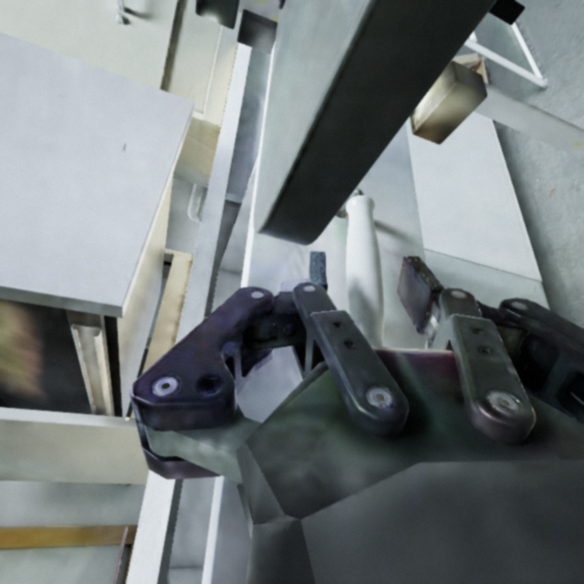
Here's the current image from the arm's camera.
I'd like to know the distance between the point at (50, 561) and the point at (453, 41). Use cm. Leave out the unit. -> 143.7
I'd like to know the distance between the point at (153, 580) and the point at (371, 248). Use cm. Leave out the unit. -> 38.0
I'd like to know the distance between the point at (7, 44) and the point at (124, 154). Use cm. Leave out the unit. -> 23.4
